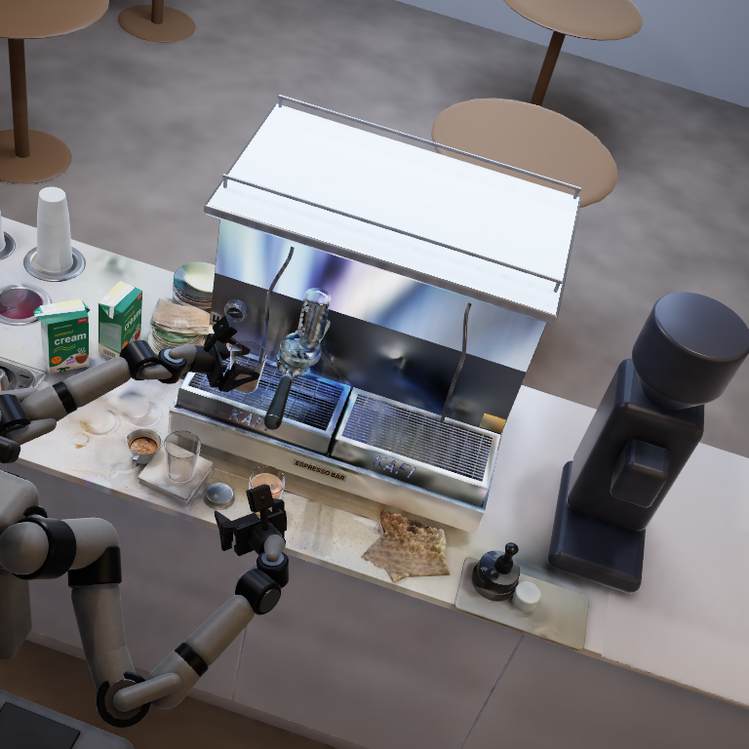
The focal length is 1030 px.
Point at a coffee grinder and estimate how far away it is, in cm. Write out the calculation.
Location: (607, 501)
Edge pixels: (578, 576), (708, 296)
Size in pixels = √((708 − 578)² + (576 − 296)²) = 309 px
Physical size ≈ 66.0 cm
Distance = focal length × physical size ÷ size in pixels = 1030 × 66.0 ÷ 309 = 220.0 cm
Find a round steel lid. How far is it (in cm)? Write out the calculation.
Location: (223, 493)
Edge pixels: (202, 496), (235, 496)
Size in pixels = 235 − 202 = 33 px
Physical size ≈ 6.9 cm
Distance = focal length × physical size ÷ size in pixels = 1030 × 6.9 ÷ 33 = 215.4 cm
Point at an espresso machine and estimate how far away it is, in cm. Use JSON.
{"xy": [306, 210], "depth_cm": 201.2}
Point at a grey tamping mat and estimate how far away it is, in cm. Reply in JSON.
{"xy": [562, 607], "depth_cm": 218.9}
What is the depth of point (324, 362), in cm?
229.1
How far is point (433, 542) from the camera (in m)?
2.231
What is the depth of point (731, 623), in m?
2.253
